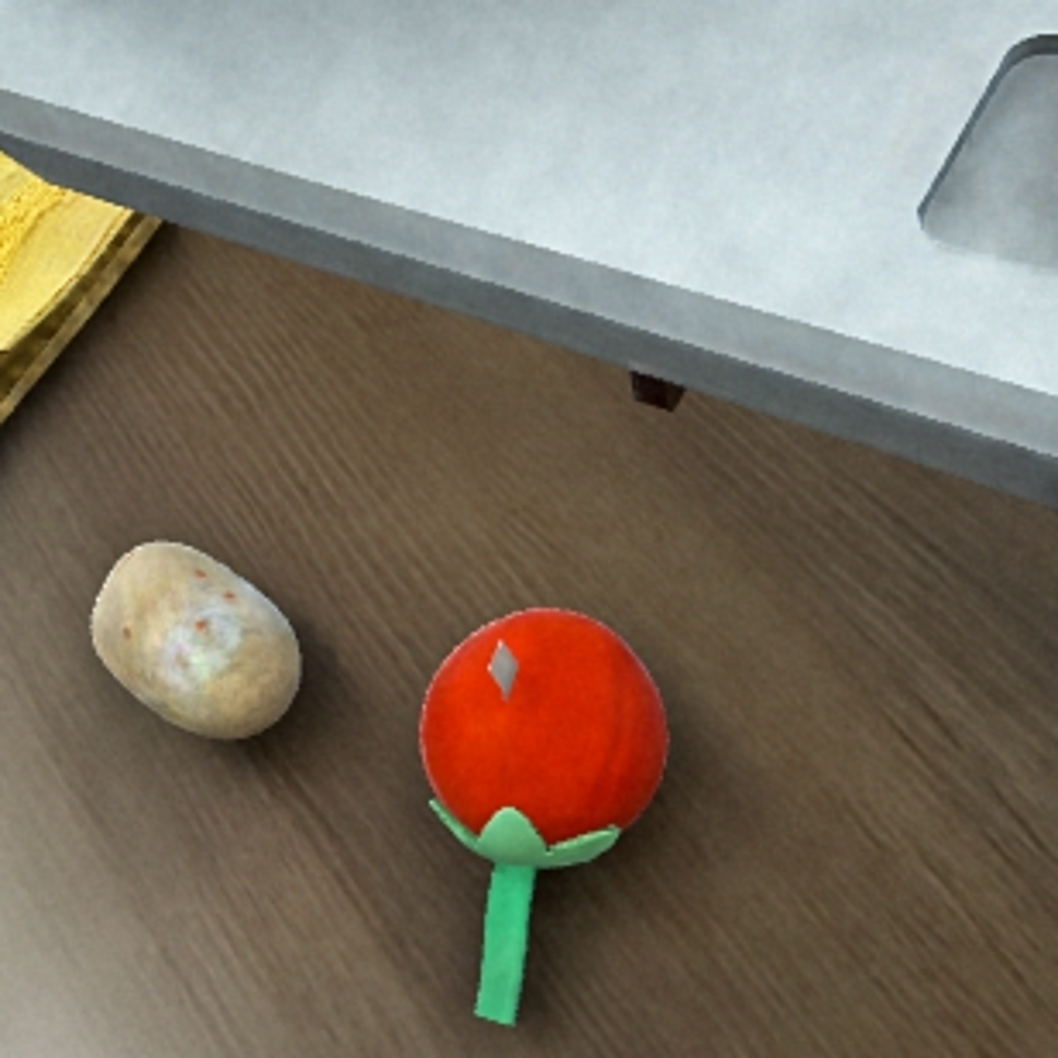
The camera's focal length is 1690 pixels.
1. Length of the toy potato near <183, 599> (longest side)?
[a] 10.2 centimeters
[b] 1.4 centimeters
[c] 2.7 centimeters
[d] 5.3 centimeters
d
2. Give your best guess for how wide the toy potato near <183, 599> is.
[a] 0.8 centimeters
[b] 1.7 centimeters
[c] 0.4 centimeters
[d] 3.6 centimeters
d
